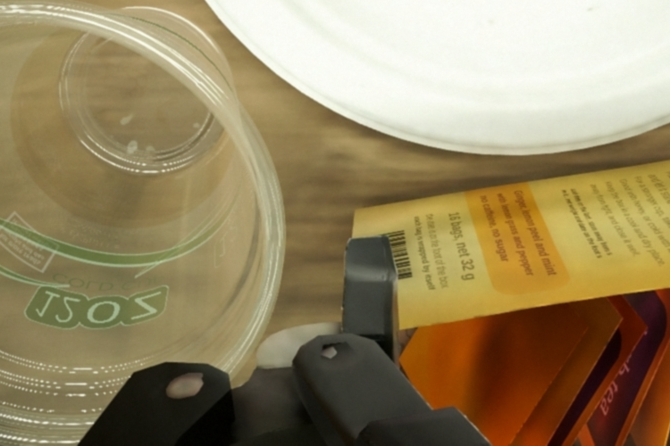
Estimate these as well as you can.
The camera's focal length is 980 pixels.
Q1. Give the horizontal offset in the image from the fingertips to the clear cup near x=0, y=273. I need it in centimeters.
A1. left by 11.8

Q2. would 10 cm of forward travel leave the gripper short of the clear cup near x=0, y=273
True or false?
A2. False

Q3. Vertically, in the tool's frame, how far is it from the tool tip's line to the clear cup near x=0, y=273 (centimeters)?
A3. down by 3.2

